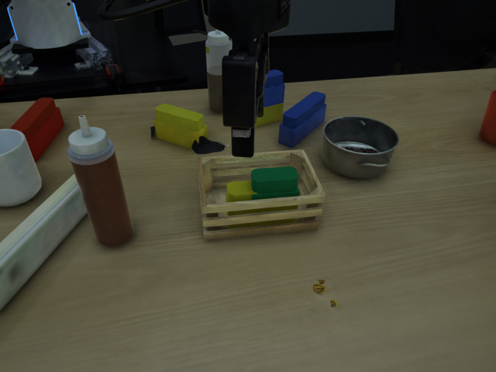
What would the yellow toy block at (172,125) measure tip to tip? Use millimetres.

100 millimeters

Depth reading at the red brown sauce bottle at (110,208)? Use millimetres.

451 millimeters

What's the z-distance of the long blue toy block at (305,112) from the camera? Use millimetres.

675 millimeters

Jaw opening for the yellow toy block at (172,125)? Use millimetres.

66 millimeters

